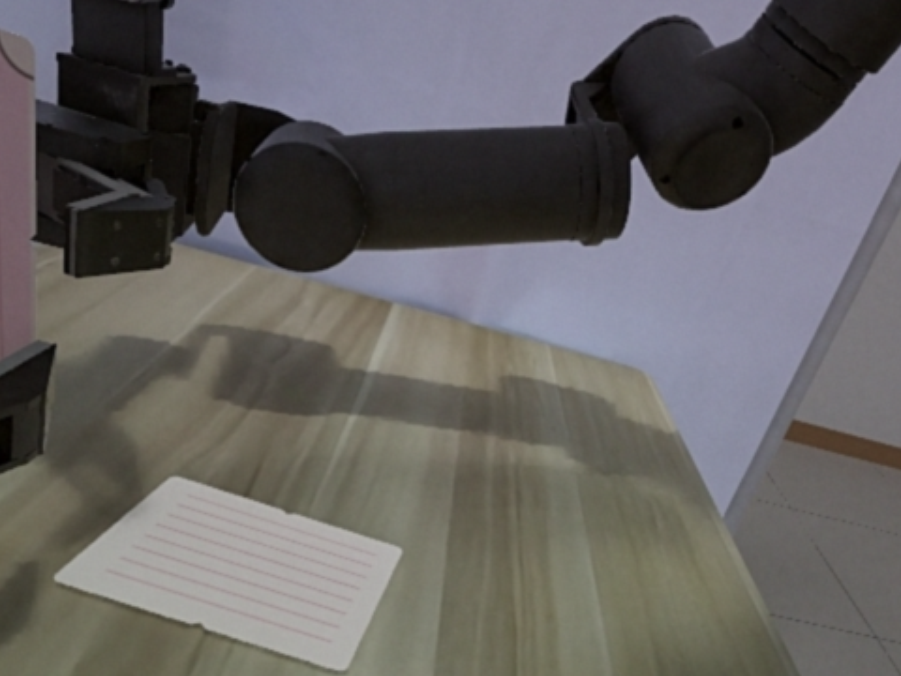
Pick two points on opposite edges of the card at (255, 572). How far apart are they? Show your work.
Real span ≈ 13.6 cm
Opposite edges: (111, 527), (375, 611)
Apparent span = √((375 - 111)² + (611 - 527)²) = 277 px
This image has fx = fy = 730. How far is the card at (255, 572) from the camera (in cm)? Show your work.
Depth = focal length · real span / apparent span = 730 · 13.6 / 277 = 35.8 cm
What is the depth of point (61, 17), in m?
0.563
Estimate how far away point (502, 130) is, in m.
0.471
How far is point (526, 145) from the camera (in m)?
0.463
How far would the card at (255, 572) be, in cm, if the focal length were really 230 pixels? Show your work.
Depth = focal length · real span / apparent span = 230 · 13.6 / 277 = 11.3 cm
